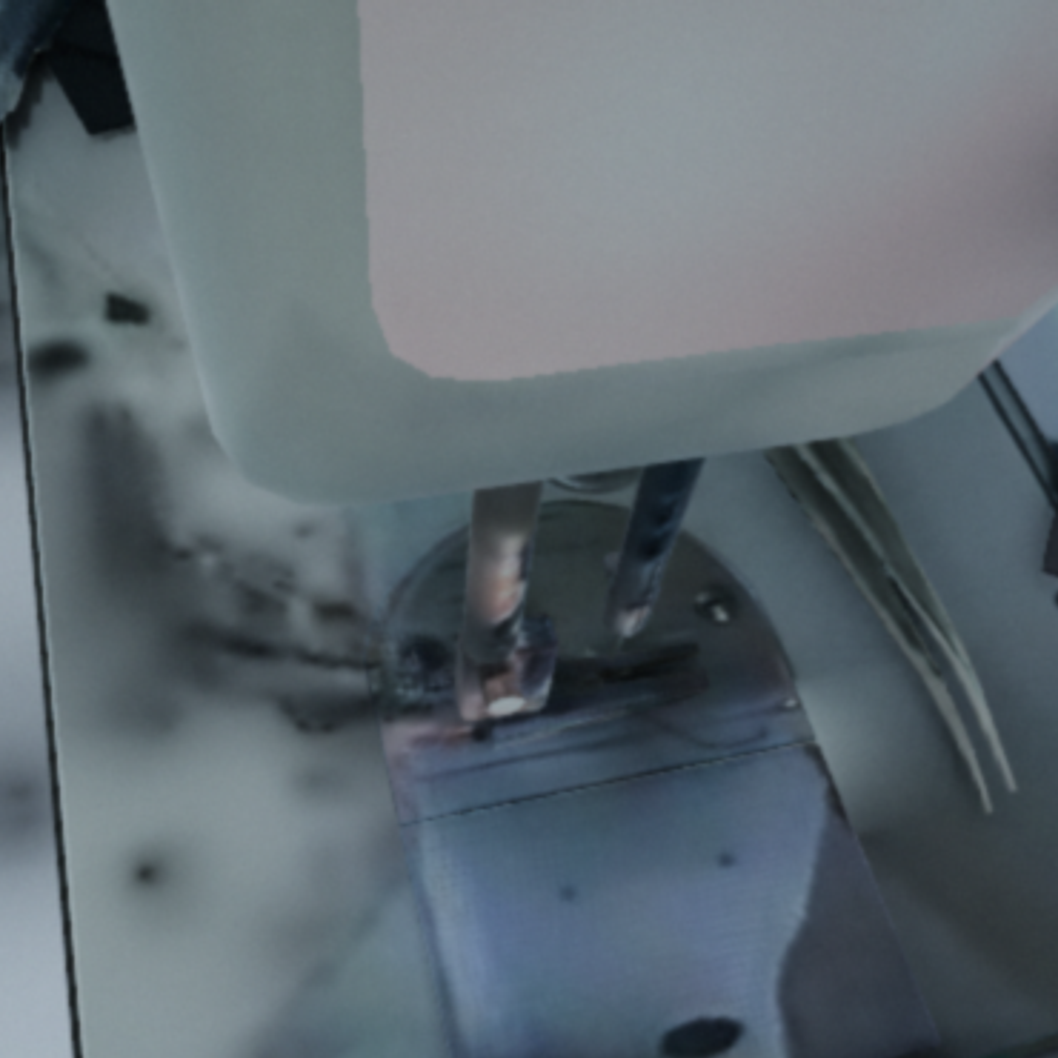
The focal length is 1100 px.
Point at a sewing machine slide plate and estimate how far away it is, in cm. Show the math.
Location: (742, 862)
Edge pixels: (435, 998), (876, 883)
Span in pixels = √((876 − 435)² + (998 − 883)²) = 456 px
Real span ≈ 6.4 cm
Depth = focal length × real span ÷ span in pixels = 1100 × 6.4 ÷ 456 = 15.4 cm
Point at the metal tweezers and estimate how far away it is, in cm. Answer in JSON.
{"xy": [822, 473], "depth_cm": 17.5}
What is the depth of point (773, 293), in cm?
5.9
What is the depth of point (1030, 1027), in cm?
14.8
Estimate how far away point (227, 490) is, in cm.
18.0
